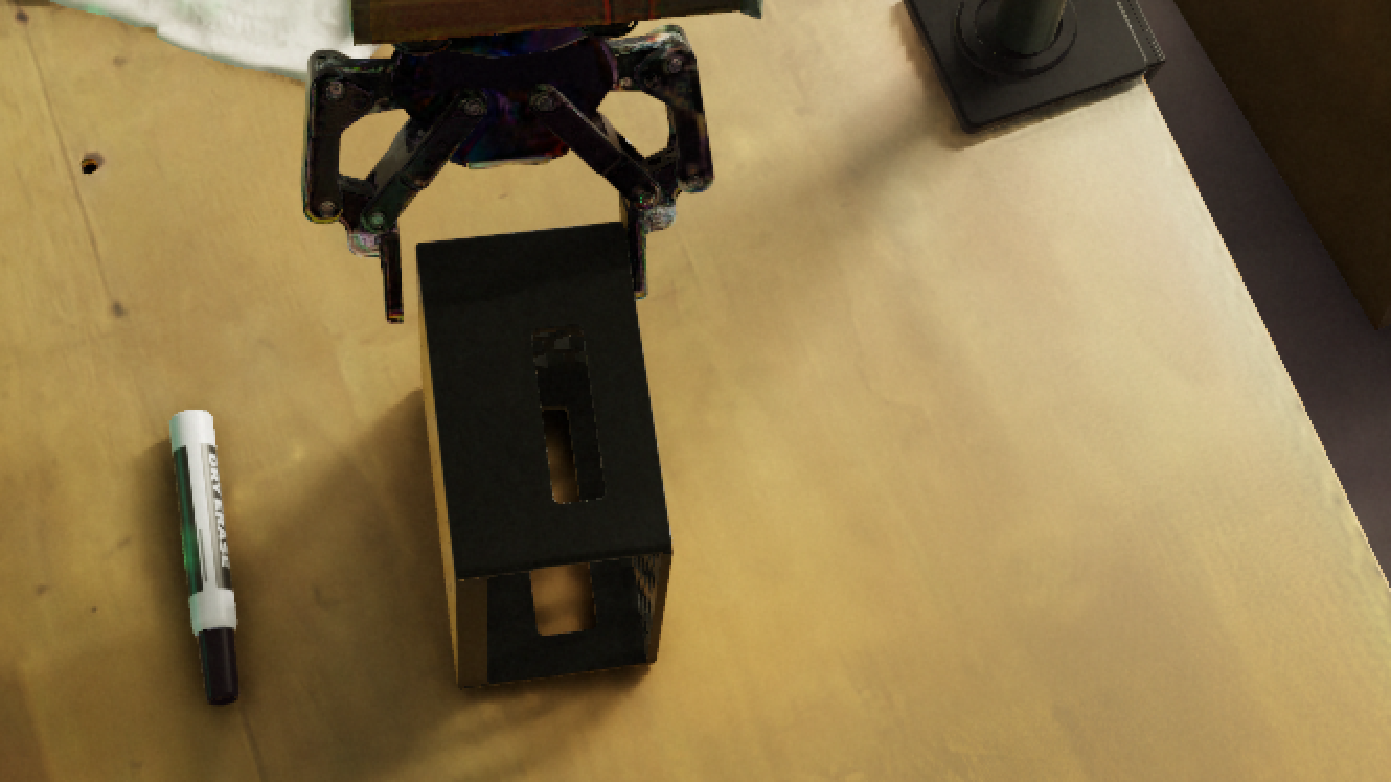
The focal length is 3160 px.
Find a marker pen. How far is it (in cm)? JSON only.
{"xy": [199, 502], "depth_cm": 125.0}
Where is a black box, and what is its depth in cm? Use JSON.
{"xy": [528, 291], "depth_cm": 118.0}
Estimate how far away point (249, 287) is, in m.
1.31
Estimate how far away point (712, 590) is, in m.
1.27
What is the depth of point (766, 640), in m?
1.27
